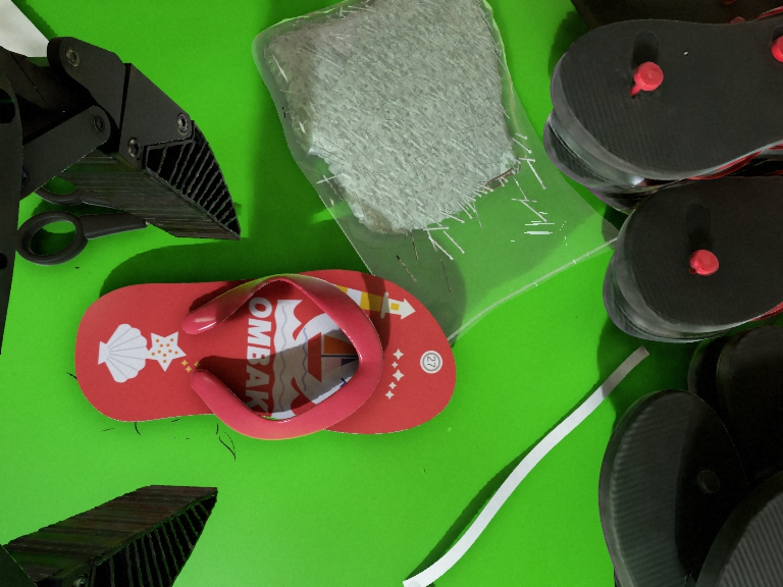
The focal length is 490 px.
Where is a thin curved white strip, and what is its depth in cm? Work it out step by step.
Location: (631, 361)
Opposite edges: (418, 583), (646, 349)
Size in pixels = √((646 - 418)² + (583 - 349)²) = 327 px
True size ≈ 18.5 cm
Depth = focal length × true size / size in pixels = 490 × 18.5 / 327 = 27.7 cm
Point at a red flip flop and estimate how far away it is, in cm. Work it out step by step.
Location: (187, 363)
Opposite edges: (75, 368), (450, 345)
Size in pixels = √((450 - 75)² + (368 - 345)²) = 376 px
True size ≈ 17.1 cm
Depth = focal length × true size / size in pixels = 490 × 17.1 / 376 = 22.3 cm
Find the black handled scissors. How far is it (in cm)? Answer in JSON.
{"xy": [33, 224], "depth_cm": 22.1}
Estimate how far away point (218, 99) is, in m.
0.258
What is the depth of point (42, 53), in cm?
23.5
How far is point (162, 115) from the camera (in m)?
0.132
